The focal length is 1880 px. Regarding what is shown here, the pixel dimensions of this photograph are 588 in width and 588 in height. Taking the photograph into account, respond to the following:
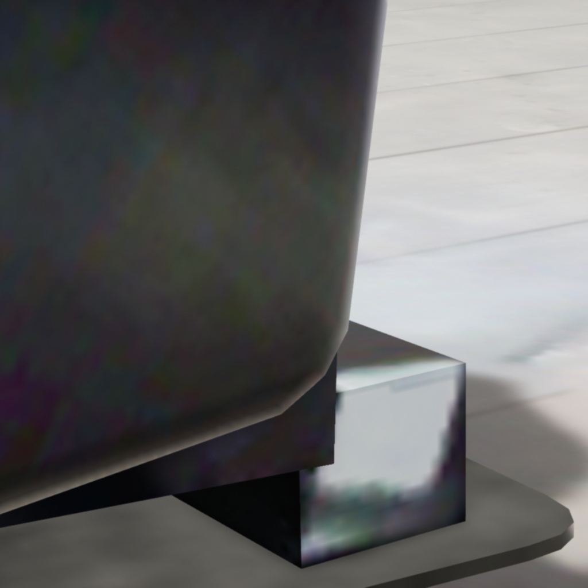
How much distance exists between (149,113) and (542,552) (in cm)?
17.5

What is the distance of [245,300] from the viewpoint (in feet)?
1.229

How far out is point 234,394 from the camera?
38.1cm

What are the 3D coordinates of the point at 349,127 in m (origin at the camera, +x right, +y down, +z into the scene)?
(0.011, -0.034, 0.386)

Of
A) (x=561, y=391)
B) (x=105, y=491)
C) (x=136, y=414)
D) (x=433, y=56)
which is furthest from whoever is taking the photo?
(x=433, y=56)

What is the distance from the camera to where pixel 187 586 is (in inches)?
17.26

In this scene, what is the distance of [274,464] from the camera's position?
1.404 ft

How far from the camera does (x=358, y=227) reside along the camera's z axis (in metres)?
0.402

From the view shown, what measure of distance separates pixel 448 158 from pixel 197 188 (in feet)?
1.997

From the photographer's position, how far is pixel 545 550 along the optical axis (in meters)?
0.462

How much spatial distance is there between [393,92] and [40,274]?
0.849 metres

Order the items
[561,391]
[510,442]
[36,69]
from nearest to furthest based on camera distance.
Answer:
[36,69]
[510,442]
[561,391]

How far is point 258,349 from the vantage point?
38.2 cm

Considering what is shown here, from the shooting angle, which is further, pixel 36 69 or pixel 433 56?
pixel 433 56

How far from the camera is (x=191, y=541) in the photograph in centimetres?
46.5

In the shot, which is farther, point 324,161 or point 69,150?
point 324,161

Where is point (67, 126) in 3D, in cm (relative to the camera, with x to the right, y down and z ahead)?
(-4.0, -2.9, 33.0)

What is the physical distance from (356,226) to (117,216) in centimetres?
7.2

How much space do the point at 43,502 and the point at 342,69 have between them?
11.0 centimetres

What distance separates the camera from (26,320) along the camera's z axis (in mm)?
334

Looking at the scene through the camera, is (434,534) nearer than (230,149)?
No

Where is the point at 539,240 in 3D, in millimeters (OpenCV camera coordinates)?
(102, -22, 781)
